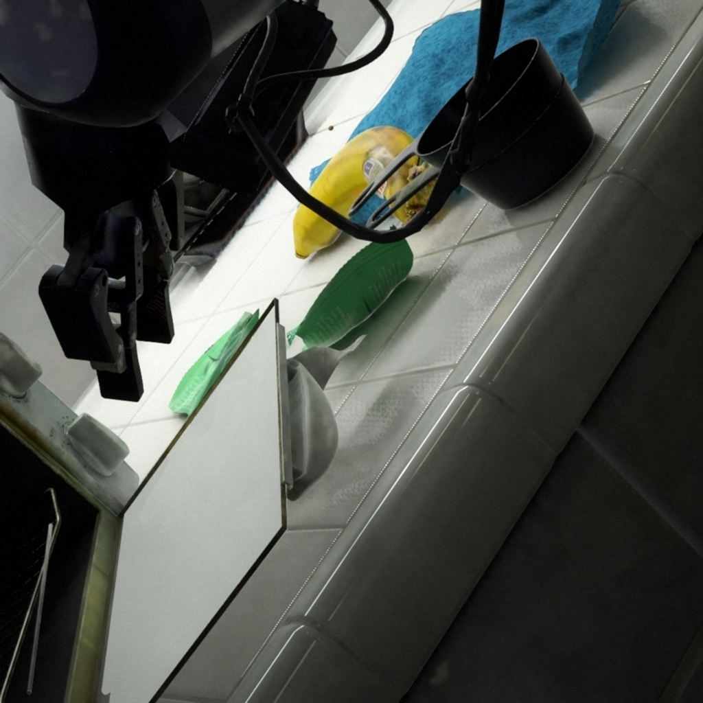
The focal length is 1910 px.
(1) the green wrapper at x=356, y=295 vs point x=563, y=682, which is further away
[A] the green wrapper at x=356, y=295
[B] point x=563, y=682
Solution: [A]
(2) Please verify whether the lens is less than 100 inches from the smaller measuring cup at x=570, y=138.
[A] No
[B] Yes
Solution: [B]
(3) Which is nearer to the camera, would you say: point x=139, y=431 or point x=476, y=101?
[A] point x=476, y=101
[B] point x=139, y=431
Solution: [A]
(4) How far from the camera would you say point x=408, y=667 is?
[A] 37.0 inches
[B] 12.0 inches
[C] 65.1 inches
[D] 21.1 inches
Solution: [A]
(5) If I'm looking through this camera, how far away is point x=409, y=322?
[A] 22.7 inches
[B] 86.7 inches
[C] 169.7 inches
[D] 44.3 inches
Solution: [D]
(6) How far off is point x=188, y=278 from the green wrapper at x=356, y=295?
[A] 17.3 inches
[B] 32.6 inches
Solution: [A]
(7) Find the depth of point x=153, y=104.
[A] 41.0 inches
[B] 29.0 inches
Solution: [B]
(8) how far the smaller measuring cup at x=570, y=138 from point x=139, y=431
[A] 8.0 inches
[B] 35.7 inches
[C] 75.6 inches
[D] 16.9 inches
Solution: [D]
